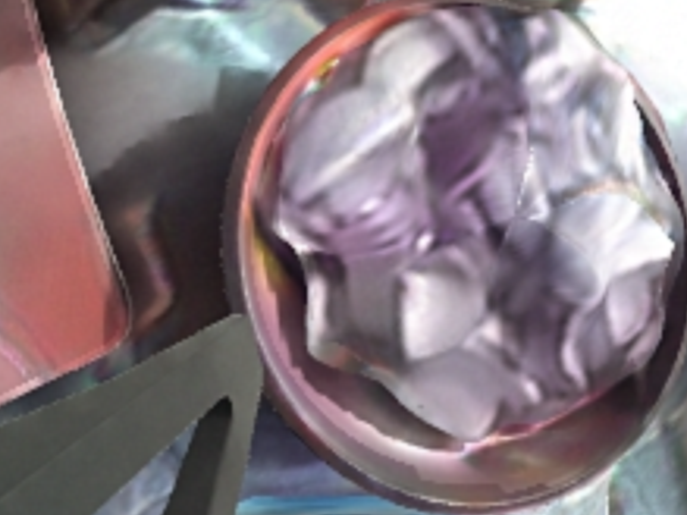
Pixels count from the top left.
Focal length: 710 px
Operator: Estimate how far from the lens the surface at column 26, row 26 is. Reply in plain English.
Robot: Around 19.7 centimeters.
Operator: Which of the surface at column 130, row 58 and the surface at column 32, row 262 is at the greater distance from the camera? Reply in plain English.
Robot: The farther one is the surface at column 130, row 58.
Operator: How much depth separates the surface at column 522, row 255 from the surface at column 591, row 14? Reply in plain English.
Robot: Around 5.9 centimeters deeper.
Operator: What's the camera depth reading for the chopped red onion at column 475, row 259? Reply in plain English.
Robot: The chopped red onion at column 475, row 259 sits about 22.0 centimeters away.
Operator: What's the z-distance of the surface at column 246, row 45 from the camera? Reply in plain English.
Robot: 23.9 centimeters or so.
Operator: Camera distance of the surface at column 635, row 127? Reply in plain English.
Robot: About 23.1 centimeters.
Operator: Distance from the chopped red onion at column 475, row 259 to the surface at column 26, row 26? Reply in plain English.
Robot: 15.9 centimeters
